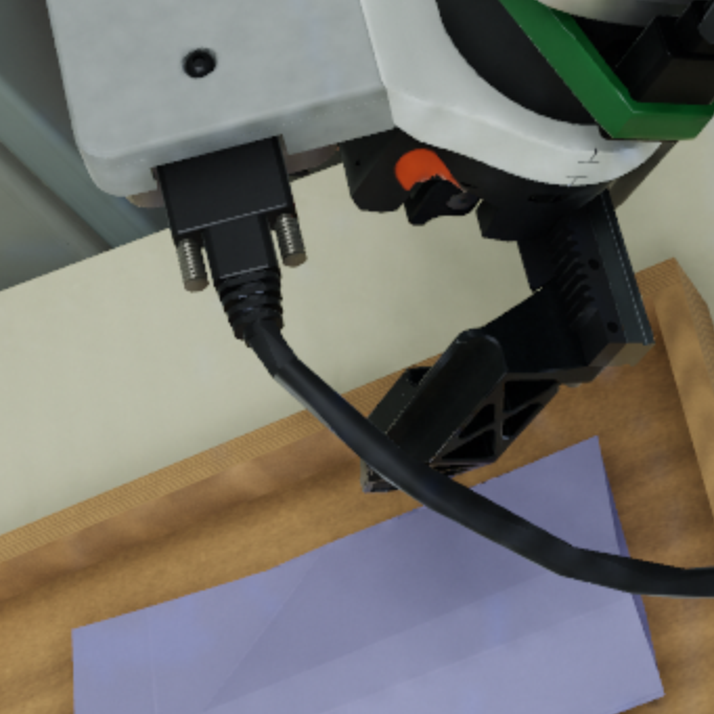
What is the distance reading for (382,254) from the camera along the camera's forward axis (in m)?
0.704

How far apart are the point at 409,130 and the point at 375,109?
0.012 meters

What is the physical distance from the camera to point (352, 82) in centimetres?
45.9

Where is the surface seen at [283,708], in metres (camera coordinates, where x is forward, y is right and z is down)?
(0.629, -0.018, 0.085)

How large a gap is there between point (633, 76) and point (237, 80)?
0.229ft

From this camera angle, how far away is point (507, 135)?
0.475m

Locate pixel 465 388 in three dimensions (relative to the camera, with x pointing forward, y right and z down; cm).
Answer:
(50.9, 2.1, 0.6)

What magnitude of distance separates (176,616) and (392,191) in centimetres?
19.4

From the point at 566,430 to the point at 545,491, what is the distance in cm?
2.1

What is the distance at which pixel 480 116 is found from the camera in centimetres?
47.2

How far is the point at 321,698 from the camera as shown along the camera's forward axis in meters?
0.625

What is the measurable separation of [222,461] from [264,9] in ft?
0.708

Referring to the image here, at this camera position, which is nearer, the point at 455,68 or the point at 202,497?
the point at 455,68

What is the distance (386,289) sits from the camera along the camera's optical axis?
2.291ft

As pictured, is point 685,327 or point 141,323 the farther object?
point 141,323

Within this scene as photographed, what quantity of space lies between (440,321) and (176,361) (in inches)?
3.14

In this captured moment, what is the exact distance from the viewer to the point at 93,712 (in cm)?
65.1

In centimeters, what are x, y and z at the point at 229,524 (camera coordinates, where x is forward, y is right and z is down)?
(67.5, -3.3, 4.3)

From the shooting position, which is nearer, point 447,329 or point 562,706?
point 562,706

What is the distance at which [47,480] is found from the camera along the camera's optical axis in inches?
28.34

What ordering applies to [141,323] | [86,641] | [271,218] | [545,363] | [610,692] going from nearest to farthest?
[271,218] < [545,363] < [610,692] < [86,641] < [141,323]

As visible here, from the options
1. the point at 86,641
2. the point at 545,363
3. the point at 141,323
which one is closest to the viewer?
the point at 545,363

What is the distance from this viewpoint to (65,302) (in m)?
0.747
